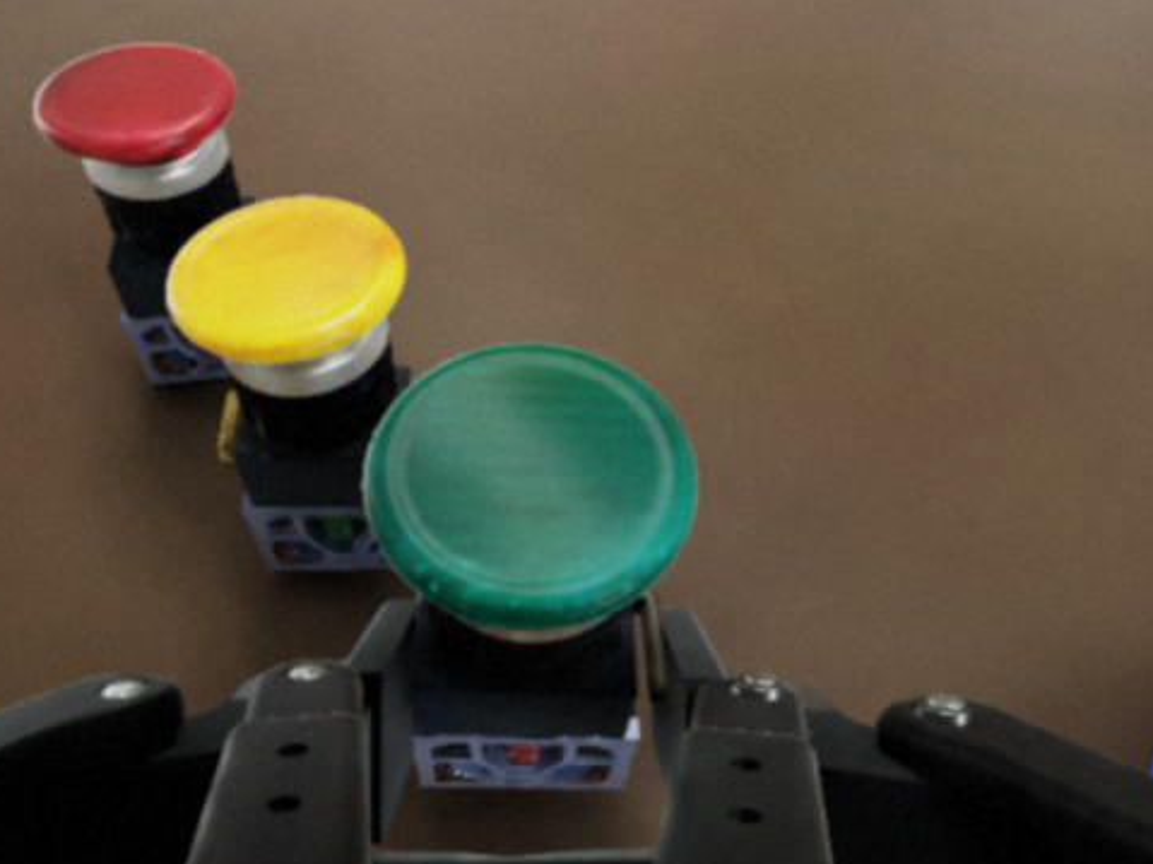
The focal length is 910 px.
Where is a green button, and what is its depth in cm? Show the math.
Position in the image: (516, 470)
Edge pixels: (392, 566), (668, 566)
Apparent size = 668 - 392 = 276 px
True size ~ 3.0 cm
Depth = focal length * true size / apparent size = 910 * 3.0 / 276 = 9.9 cm
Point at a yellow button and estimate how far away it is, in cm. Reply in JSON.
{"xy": [292, 270], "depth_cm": 14.7}
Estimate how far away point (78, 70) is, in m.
0.189
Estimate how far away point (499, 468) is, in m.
0.105
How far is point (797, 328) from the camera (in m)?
0.248
